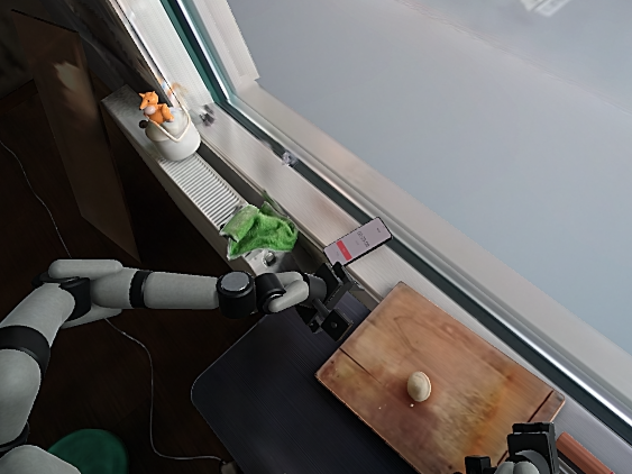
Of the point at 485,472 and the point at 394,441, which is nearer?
the point at 485,472

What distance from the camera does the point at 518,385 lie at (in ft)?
3.87

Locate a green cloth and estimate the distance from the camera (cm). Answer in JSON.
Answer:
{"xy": [271, 233], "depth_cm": 157.4}

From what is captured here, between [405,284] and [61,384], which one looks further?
[61,384]

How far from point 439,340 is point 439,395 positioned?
10.8 centimetres

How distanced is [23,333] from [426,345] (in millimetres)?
705

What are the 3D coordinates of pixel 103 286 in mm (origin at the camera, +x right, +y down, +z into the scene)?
(-347, 75, 1131)

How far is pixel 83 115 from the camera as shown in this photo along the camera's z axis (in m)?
2.22

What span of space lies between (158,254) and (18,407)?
1.75 m

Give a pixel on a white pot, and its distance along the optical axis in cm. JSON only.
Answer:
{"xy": [166, 139], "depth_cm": 175.4}

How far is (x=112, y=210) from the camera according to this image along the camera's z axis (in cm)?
251.8

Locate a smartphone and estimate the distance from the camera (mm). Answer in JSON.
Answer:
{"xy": [354, 251], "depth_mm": 1474}

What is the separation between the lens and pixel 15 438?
913 mm

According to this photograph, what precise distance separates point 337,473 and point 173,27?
118.7 cm

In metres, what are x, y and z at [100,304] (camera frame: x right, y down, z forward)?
(-0.355, 0.106, 1.146)

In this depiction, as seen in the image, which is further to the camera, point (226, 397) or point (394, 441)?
point (226, 397)

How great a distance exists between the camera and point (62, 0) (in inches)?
97.84

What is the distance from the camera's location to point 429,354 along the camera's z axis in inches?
49.86

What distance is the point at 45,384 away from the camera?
241.1 cm

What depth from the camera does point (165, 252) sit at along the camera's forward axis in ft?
8.53
